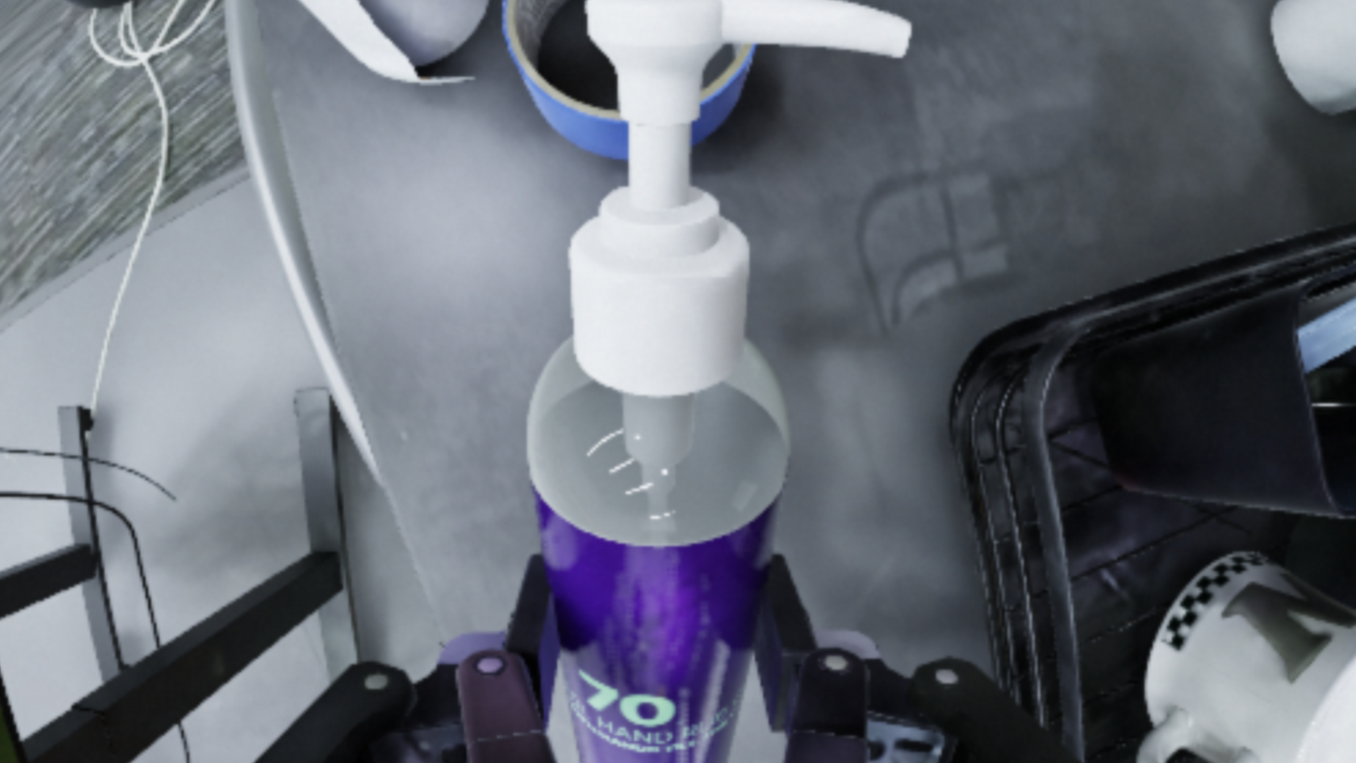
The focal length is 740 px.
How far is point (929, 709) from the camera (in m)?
0.11
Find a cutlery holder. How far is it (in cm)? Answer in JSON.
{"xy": [1233, 396], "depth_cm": 14.0}
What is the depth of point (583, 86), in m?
0.26
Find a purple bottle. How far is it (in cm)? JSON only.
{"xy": [668, 492], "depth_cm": 11.0}
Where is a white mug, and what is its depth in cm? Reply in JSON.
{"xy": [1253, 632], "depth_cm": 18.7}
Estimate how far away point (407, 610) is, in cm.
120.0
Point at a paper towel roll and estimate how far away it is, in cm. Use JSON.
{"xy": [1340, 23], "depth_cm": 18.7}
